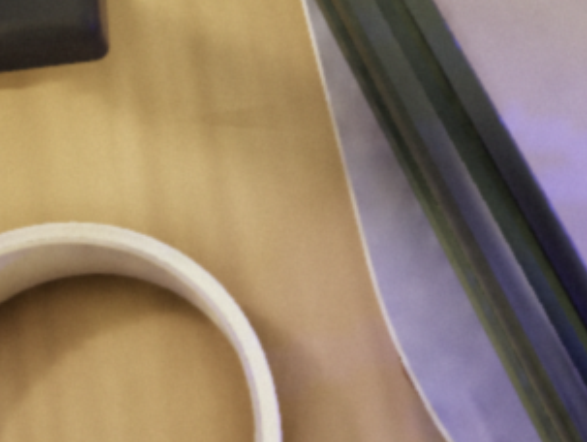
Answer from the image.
Seen from the camera, the spot at column 202, row 382 lies at a depth of 17 centimetres.
From where the picture was taken, the spot at column 223, row 225 is about 18 centimetres away.
The distance separating the spot at column 202, row 382 and the spot at column 436, row 126 is roughly 8 centimetres.
Of the spot at column 8, row 8 and the spot at column 436, row 126, the one in front from the camera's view is the spot at column 436, row 126.
From where the picture was taken, the spot at column 274, row 202 is about 18 centimetres away.
Measured in 3D, the distance from the spot at column 210, row 204 to the spot at column 8, row 8 is 7 centimetres.
The spot at column 72, row 183 appears at a camera distance of 18 centimetres.
The spot at column 210, row 204 lies at roughly 18 centimetres from the camera.
